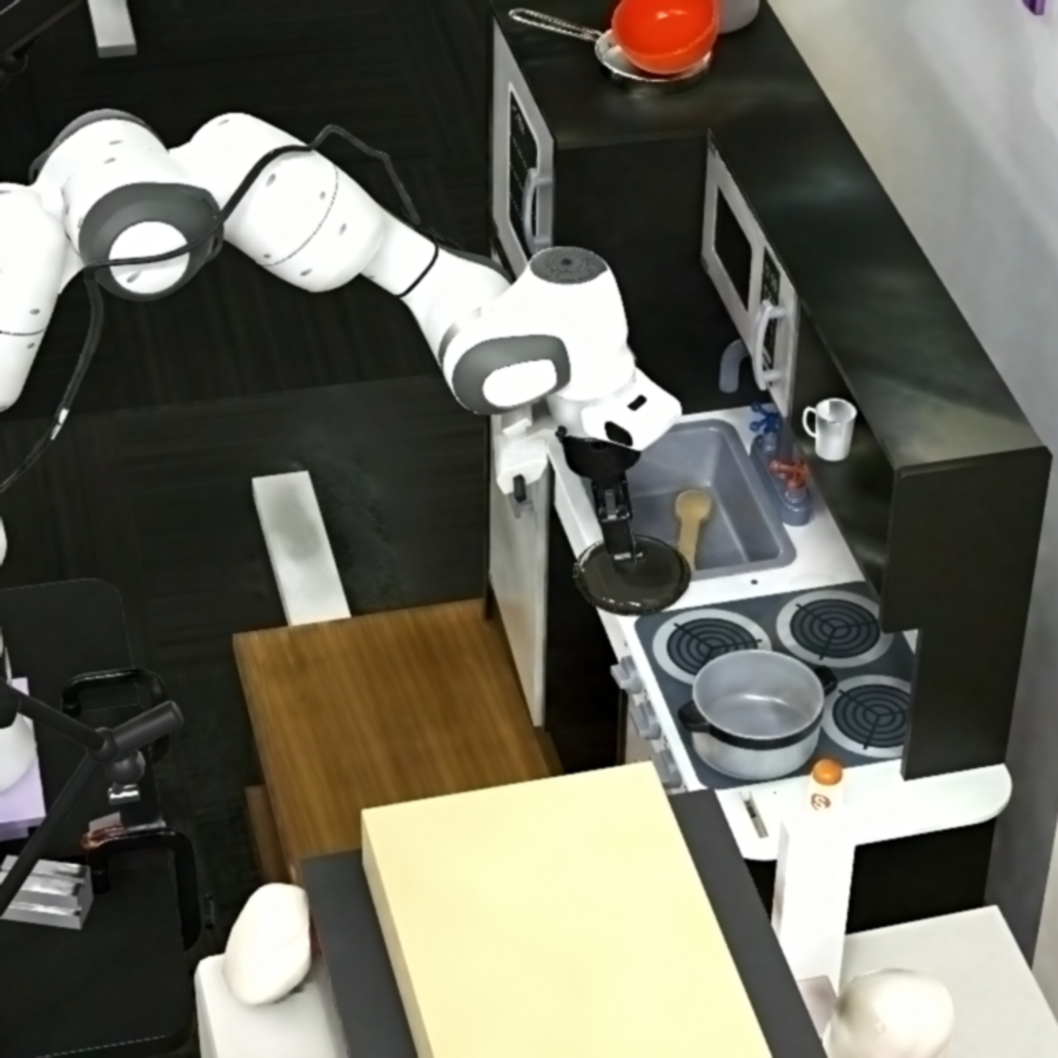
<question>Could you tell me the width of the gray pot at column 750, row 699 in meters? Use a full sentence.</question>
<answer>Edge to edge, the gray pot at column 750, row 699 spans 0.13 m.</answer>
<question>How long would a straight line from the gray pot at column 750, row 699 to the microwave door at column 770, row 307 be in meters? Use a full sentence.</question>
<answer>The direct distance between the gray pot at column 750, row 699 and the microwave door at column 770, row 307 works out to 0.38 m.</answer>
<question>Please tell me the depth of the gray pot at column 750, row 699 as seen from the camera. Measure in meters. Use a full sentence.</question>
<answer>The depth at the gray pot at column 750, row 699 is 2.88 m.</answer>
